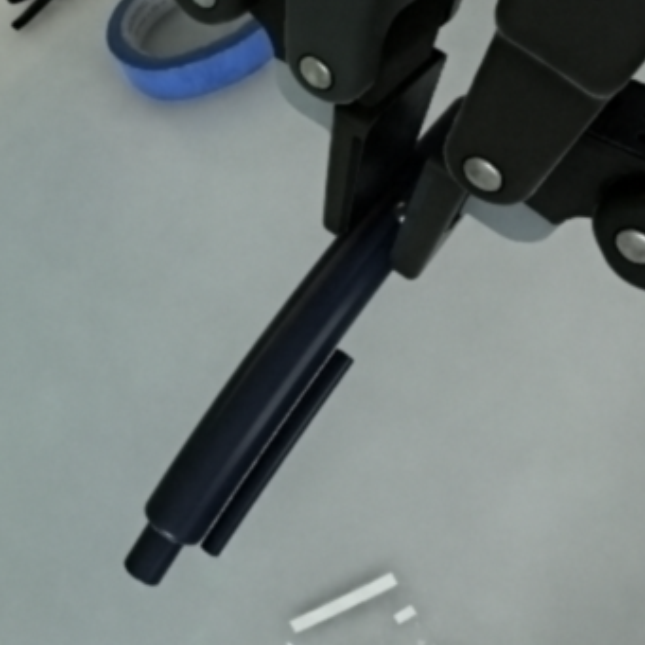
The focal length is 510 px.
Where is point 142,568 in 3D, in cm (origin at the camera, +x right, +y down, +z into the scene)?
(-3.4, 4.3, 8.1)

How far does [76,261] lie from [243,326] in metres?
0.089

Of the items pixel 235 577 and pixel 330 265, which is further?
pixel 235 577

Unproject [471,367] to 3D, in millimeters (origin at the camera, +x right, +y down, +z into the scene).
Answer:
(58, 17, 190)

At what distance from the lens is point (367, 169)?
78 millimetres

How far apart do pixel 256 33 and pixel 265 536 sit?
0.217 metres

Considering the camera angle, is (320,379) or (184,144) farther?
(184,144)

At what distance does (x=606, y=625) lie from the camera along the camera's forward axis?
15.8 cm

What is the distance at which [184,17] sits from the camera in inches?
9.89

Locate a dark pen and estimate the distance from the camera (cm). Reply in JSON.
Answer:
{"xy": [343, 290], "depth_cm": 8.9}

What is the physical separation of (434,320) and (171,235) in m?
0.118

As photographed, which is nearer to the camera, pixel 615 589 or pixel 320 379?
pixel 320 379

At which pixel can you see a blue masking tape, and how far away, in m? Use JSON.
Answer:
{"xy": [182, 74], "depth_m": 0.215}

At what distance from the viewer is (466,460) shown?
181 mm

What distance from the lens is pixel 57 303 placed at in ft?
0.701

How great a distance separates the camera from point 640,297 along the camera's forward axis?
0.626 ft

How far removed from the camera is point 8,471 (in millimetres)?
197

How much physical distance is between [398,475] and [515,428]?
4.9cm

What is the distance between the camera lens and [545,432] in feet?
0.594
